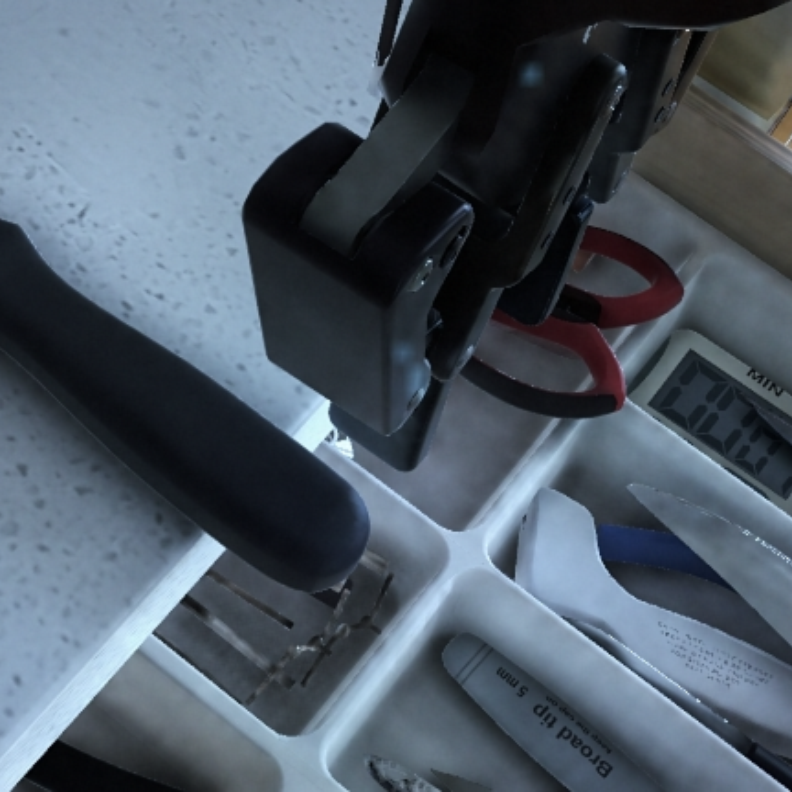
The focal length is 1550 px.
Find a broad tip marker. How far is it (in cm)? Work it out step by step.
Position in the image: (505, 681)
Opposite edges: (527, 751), (568, 705)
Size in the image = √((568 − 527)² + (751 − 705)²) = 62 px
Actual size ≈ 2.1 cm
Depth = focal length × actual size ÷ size in the image = 1550 × 2.1 ÷ 62 = 52.5 cm
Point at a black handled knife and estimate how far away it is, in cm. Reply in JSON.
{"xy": [77, 360], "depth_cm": 36.9}
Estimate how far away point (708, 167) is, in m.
0.601
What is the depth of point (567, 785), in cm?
51.3
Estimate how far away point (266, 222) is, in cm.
22.3
